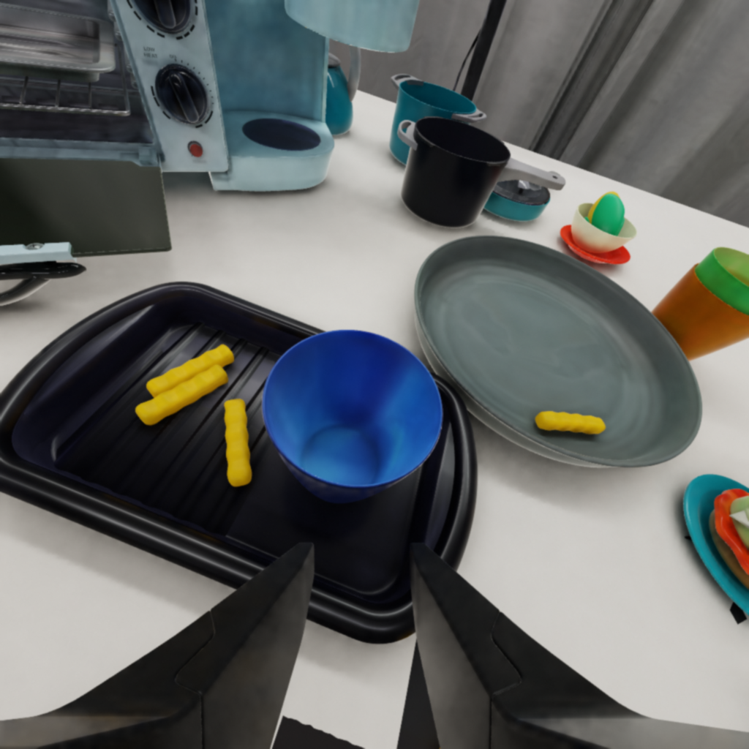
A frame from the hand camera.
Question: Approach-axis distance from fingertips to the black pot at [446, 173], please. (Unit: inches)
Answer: 10.3

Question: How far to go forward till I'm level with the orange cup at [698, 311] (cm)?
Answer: 18.8

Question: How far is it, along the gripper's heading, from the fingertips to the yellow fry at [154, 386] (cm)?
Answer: 10.0

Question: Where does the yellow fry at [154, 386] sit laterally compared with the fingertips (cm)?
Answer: left by 12.9

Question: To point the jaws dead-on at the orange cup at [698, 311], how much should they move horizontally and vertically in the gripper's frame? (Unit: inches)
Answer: right by 11.2, up by 4.0

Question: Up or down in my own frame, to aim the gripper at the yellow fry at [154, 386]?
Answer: up

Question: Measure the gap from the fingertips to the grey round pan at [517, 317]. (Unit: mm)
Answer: 290

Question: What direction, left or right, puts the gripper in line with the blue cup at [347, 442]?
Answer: left

